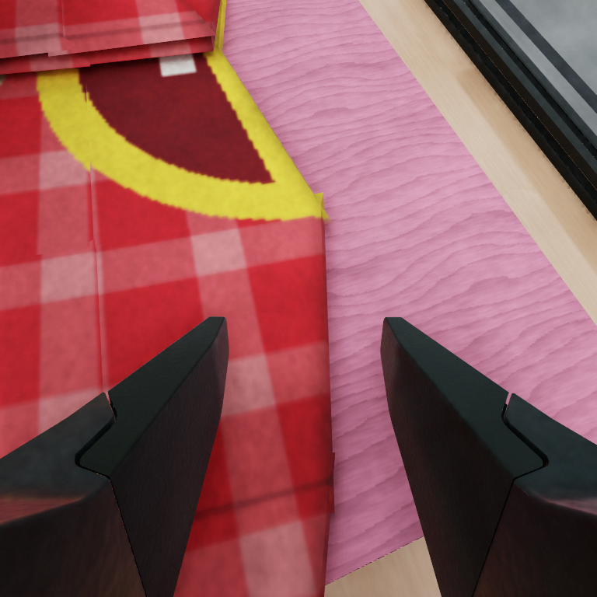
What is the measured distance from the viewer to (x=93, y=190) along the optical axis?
13.3 centimetres

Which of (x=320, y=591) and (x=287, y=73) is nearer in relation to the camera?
(x=320, y=591)

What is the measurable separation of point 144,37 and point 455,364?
0.152 meters

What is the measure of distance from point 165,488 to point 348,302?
0.248ft

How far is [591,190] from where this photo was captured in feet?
0.881

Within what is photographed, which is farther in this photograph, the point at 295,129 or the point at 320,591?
the point at 295,129

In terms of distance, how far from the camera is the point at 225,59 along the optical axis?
16.0cm

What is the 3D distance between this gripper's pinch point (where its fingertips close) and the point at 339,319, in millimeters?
27

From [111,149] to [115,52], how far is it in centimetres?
4.2

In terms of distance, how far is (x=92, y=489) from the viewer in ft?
0.148

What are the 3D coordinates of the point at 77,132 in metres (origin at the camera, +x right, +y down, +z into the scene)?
(-0.072, -0.054, 0.142)

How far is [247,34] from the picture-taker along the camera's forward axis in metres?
0.174

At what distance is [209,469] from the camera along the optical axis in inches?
3.96

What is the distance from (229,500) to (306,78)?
0.145 metres

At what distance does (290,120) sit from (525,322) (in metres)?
0.102

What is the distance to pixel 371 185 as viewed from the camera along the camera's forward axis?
0.144 meters

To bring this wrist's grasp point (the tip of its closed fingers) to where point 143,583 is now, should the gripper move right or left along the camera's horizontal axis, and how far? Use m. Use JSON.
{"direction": "left", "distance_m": 0.022}

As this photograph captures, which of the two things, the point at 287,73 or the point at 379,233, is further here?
the point at 287,73

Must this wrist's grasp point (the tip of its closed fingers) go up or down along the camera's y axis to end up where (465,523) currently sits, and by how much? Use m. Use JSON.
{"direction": "down", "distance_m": 0.022}

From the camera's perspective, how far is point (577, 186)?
272mm

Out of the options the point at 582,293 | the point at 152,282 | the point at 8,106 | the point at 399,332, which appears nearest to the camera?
the point at 399,332

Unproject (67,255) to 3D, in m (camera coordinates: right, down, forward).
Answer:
(-0.065, -0.012, 0.123)

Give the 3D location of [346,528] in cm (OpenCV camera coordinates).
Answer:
(1.1, 5.3, 10.1)

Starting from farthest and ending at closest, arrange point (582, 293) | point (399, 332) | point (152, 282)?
point (582, 293), point (152, 282), point (399, 332)

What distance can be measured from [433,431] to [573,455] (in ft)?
0.068

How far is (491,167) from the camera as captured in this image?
0.282 m

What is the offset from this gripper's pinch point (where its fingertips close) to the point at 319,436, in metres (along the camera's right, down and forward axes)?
(0.004, 0.024, 0.006)
